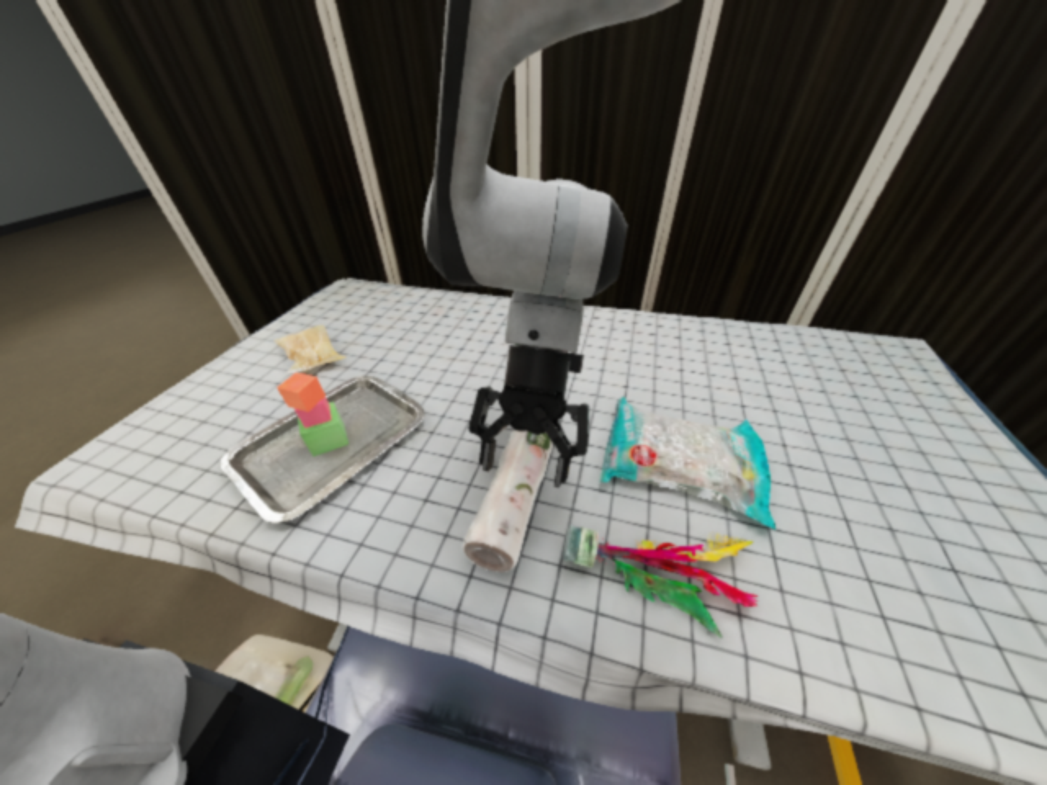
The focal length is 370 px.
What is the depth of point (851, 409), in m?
0.62
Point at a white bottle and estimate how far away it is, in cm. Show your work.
Location: (524, 462)
Edge pixels: (487, 491), (531, 505)
Size in pixels = √((531 − 487)² + (505 − 491)²) = 46 px
True size ≈ 5.5 cm
Distance = focal length × true size ÷ size in pixels = 370 × 5.5 ÷ 46 = 44.2 cm
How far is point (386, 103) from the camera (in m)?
1.06
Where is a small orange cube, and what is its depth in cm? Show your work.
Location: (306, 391)
Edge pixels: (286, 404), (317, 379)
Size in pixels = √((317 − 286)² + (404 − 379)²) = 40 px
True size ≈ 5.5 cm
Distance = focal length × true size ÷ size in pixels = 370 × 5.5 ÷ 40 = 50.9 cm
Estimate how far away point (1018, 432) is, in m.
0.84
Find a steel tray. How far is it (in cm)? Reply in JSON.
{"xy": [264, 463], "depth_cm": 54.5}
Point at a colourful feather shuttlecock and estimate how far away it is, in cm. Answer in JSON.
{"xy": [586, 543], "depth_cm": 40.7}
